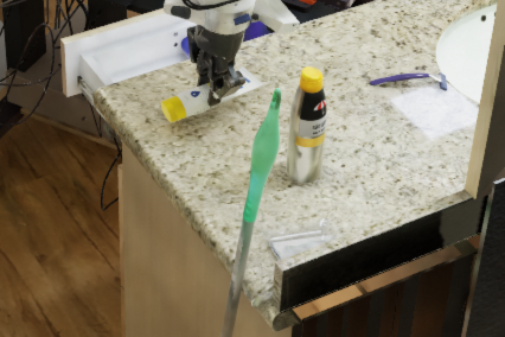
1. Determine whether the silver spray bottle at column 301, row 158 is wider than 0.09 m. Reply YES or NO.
NO
